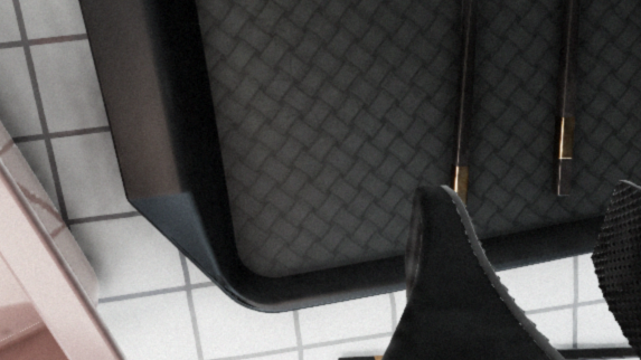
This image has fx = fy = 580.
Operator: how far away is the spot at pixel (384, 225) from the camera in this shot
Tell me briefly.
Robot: About 27.2 cm.
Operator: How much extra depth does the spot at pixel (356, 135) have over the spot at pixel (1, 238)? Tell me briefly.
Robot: by 9.0 cm
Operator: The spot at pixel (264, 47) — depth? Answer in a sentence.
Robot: I'd estimate 24.8 cm.
